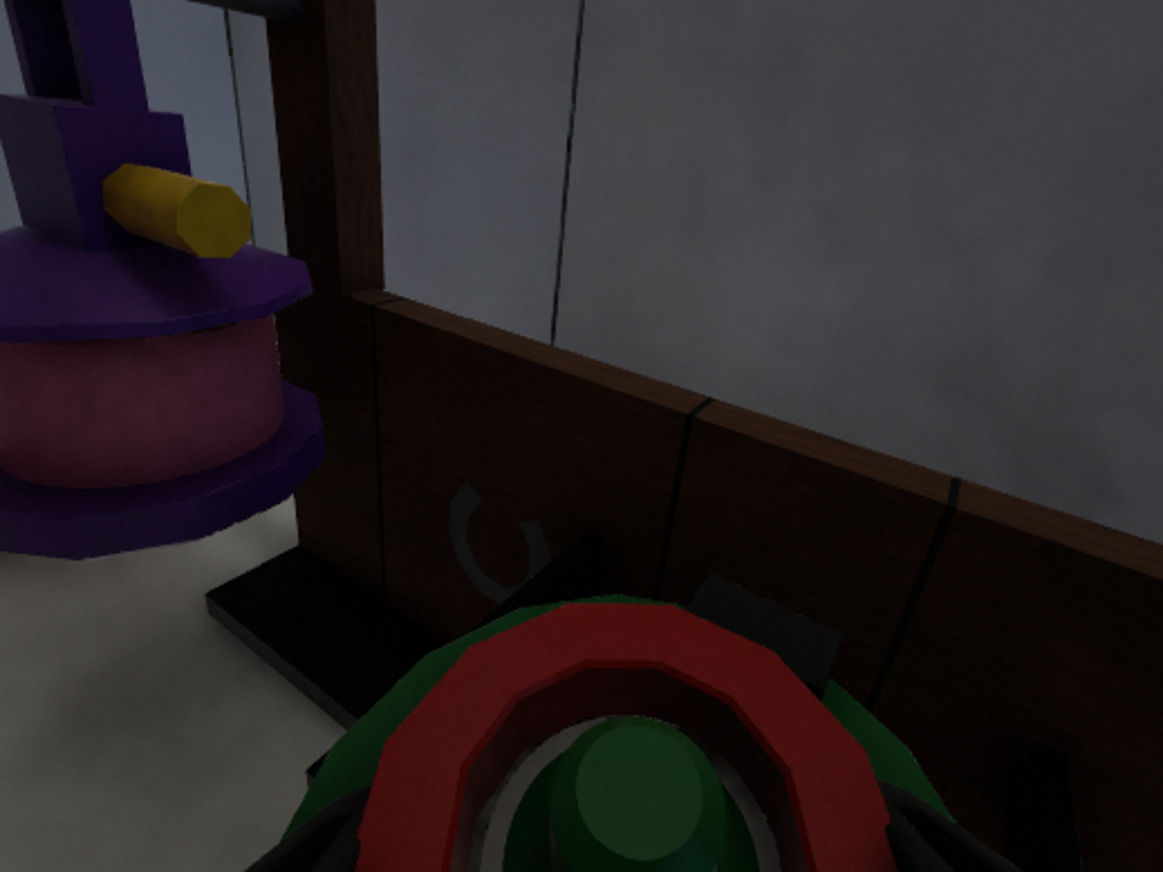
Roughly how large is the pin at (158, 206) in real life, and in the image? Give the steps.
Physical size ≈ 3.8 cm
Edge pixels: (103, 193), (250, 230)
Apparent size = √((250 − 103)² + (230 − 193)²) = 152 px
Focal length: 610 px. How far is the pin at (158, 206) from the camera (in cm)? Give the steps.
Depth = focal length × physical size / apparent size = 610 × 3.8 / 152 = 15.2 cm
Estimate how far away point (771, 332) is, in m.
0.344
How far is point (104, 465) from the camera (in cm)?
16.3
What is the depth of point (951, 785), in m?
0.152
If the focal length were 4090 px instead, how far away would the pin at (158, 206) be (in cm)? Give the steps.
Depth = focal length × physical size / apparent size = 4090 × 3.8 / 152 = 102.2 cm
